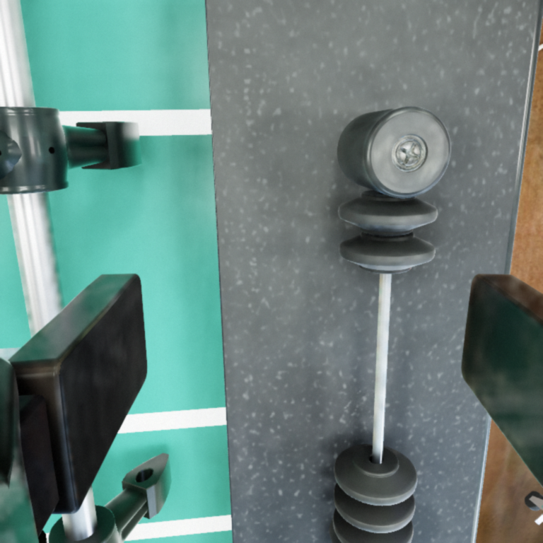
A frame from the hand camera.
Which has the lower depth value, the point at <214, 426> or the point at <466, 29>? Answer in a sentence.
The point at <214, 426> and the point at <466, 29> differ in depth, and the closer of them is the point at <466, 29>.
Between the dark grey cylinder near <397, 149> and the point at <369, 219>, what's the distance? Answer in a sentence.
A straight line from the dark grey cylinder near <397, 149> to the point at <369, 219> would be 2.2 cm long.
Are the camera and the dark grey cylinder near <397, 149> more than 20 cm apart? Write 1 for yes and 0 for no.
0
